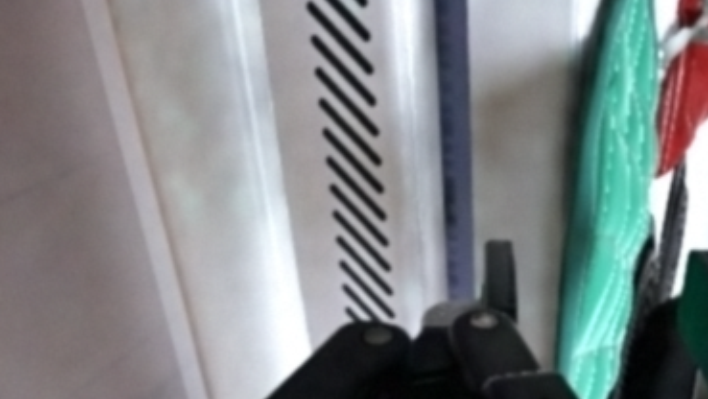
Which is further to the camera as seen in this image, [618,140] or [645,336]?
[645,336]

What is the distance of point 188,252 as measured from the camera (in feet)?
0.673

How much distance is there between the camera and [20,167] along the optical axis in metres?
0.342

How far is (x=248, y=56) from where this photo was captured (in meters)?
0.172

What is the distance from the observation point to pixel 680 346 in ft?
1.140

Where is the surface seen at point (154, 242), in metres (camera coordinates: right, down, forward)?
(-0.082, 0.018, 0.317)

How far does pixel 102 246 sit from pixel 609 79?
9.63 inches

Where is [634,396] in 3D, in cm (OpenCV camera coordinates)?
(15.0, 10.6, 34.8)

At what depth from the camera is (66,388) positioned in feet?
1.362

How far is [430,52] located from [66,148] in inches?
6.89

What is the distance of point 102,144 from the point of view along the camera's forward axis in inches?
11.99

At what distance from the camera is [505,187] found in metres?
0.209

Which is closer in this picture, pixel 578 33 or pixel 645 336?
pixel 578 33

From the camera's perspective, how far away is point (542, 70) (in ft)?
0.610

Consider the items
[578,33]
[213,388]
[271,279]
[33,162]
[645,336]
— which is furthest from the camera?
[645,336]

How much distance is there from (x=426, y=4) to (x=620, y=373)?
23.4 cm

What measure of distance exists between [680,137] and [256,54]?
359mm
